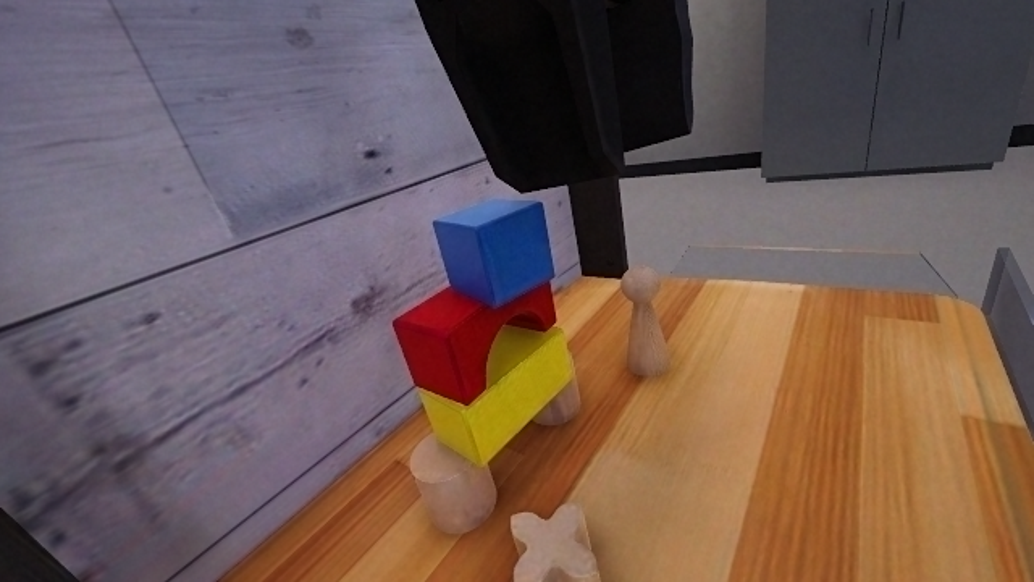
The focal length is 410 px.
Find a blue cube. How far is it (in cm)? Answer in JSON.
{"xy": [498, 248], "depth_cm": 13.1}
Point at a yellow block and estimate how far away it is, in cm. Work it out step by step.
Location: (522, 393)
Edges: (437, 439), (556, 326)
Span in pixels = sqrt((556 - 437)**2 + (439 - 326)**2) = 164 px
Real span ~ 6.7 cm
Depth = focal length * real span / span in pixels = 410 * 6.7 / 164 = 16.8 cm
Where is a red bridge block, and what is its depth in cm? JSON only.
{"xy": [441, 338], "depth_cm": 13.0}
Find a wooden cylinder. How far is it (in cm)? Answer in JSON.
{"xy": [462, 508], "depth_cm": 15.8}
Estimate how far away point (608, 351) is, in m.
0.253
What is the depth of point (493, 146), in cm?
7.8
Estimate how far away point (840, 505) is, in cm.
14.2
